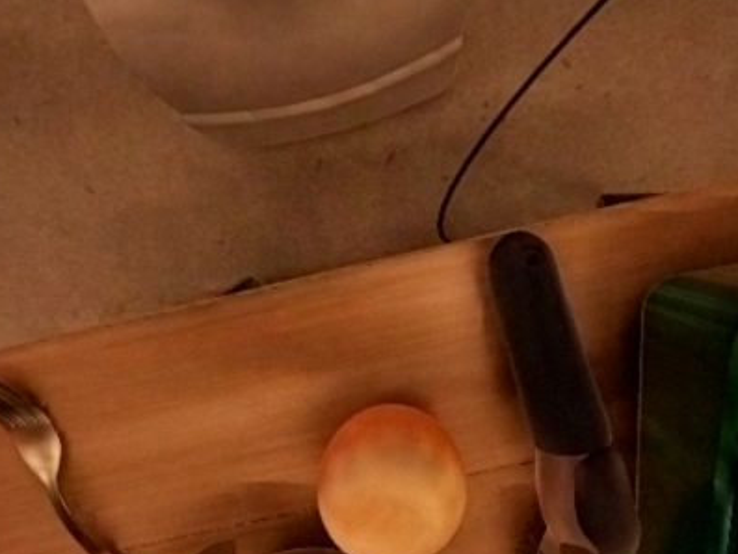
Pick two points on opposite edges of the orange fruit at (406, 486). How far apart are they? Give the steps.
Real span ≈ 6.7 cm
Opposite edges: (317, 486), (466, 486)
Span in pixels = 466 − 317 = 149 px
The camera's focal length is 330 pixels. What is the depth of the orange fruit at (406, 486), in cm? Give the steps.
Depth = focal length × real span / span in pixels = 330 × 6.7 / 149 = 14.8 cm
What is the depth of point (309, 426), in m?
0.197
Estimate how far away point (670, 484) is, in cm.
17.9
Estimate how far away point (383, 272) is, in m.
0.173
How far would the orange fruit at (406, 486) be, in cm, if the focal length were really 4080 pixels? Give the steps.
Depth = focal length × real span / span in pixels = 4080 × 6.7 / 149 = 183.5 cm
